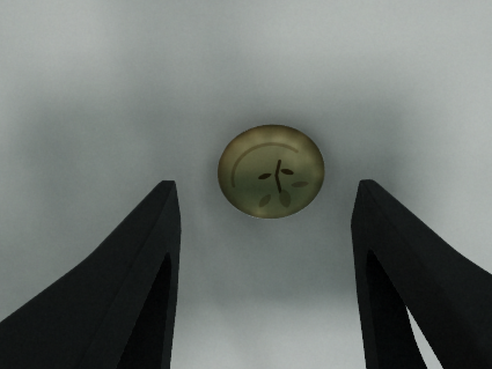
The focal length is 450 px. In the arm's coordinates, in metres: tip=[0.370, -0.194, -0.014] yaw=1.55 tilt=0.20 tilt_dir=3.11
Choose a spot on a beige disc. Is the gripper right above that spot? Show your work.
Beige disc: pixel (273, 176)
Spot straight below the gripper: (266, 186)
Gap right in the image: about 0.002 m
Gap up in the image: about 0.002 m
Image right, in the arm's axes = (cos(yaw), sin(yaw)) = (cos(1.55), sin(1.55)) = (0.021, 1.000)
Image up, in the arm's axes = (-sin(yaw), cos(yaw)) = (-1.000, 0.021)
Move = gap right * image right + gap up * image up = 0.002 * (0.021, 1.000) + 0.002 * (-1.000, 0.021) = (-0.002, 0.002) m
New position = tip + move = (0.370, -0.194) + (-0.002, 0.002) = (0.368, -0.192) m
Distance to move = sqrt((-0.002)^2 + 0.002^2) = 0.003 m
Lined up (within 0.02 m)? 0.003 < 0.02, so yes
